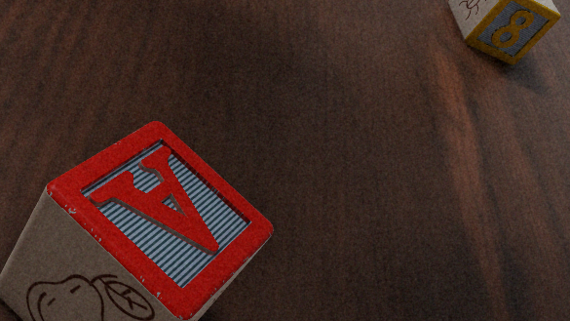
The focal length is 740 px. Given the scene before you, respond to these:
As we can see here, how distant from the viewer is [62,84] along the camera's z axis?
0.570ft

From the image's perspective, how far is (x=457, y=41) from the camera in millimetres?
320

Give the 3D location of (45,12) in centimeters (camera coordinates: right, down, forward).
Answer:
(-6.2, -3.8, 18.8)

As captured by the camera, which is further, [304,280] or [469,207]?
[469,207]

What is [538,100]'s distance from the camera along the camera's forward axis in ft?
1.064

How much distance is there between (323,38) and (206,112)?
0.253 feet

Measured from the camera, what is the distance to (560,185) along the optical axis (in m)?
0.279

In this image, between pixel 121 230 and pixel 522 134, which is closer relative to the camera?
pixel 121 230

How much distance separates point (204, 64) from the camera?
20.9 cm

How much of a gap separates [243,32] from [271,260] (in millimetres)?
88

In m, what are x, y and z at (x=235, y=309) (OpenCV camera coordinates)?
(-0.011, 0.032, 0.157)

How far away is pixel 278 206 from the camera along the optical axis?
0.611ft

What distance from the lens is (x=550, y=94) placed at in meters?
0.336

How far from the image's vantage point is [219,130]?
194 millimetres

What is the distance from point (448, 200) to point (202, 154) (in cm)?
8.7

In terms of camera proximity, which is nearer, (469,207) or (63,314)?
(63,314)

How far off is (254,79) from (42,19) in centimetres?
6.3
